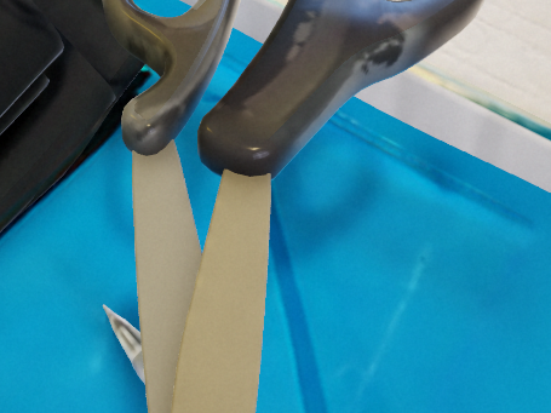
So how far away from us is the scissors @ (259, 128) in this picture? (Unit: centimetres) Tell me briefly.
About 15.7 cm from the camera.
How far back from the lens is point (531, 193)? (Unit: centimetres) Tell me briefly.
28.7 cm or so.
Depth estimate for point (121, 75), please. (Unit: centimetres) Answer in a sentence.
It's 28.8 cm away.
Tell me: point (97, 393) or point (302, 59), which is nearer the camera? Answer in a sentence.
The nearer one is point (302, 59).
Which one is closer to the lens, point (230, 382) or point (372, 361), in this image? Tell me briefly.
Closer: point (230, 382)
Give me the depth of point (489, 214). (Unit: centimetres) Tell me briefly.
28.1 cm or so.
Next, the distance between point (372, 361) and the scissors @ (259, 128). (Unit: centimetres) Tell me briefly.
Somewhere around 11.7 cm.
